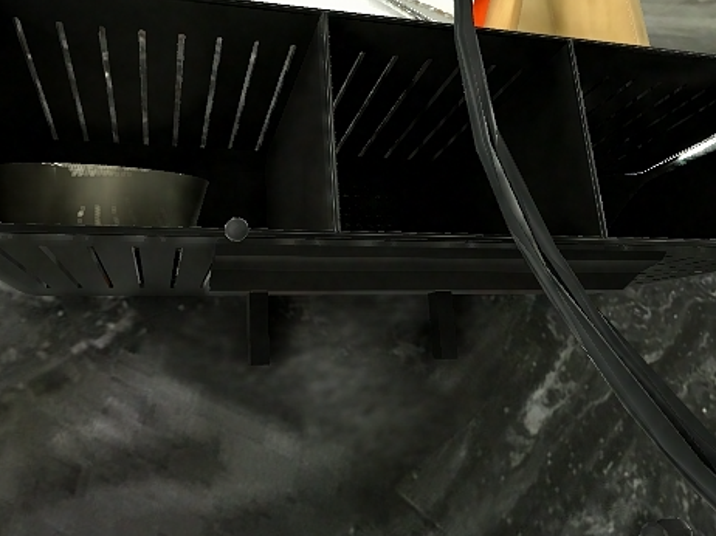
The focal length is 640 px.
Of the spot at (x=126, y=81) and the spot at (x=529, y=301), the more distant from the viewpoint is the spot at (x=529, y=301).
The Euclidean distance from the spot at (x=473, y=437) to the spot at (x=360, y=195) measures 10.9 cm.
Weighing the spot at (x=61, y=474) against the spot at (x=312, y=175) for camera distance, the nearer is the spot at (x=312, y=175).
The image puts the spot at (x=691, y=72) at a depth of 20.1 cm.
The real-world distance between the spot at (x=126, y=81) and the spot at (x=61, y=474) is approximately 13.5 cm.
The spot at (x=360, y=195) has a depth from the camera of 24.8 cm.
